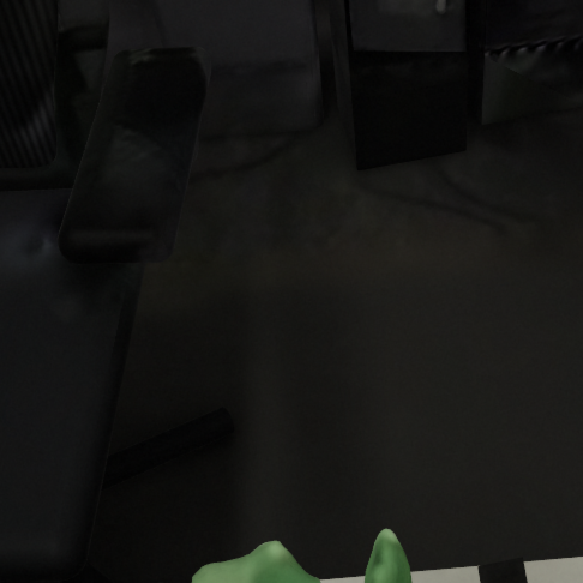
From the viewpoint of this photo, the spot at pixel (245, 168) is 1.76 meters away.
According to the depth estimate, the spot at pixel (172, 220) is 0.75 meters from the camera.
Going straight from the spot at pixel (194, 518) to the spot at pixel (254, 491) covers 0.09 meters.
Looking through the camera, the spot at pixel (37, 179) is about 1.11 meters away.
